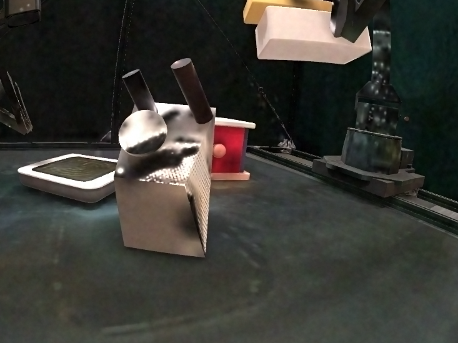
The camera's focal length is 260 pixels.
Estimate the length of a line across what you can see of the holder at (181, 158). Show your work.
True size ≈ 13.0 cm
Opposite edges: (157, 251), (167, 103)
Apparent size = √((167 - 157)² + (251 - 103)²) = 148 px
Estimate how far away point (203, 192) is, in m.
0.206
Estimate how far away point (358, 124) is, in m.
0.472
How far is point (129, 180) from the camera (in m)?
0.179
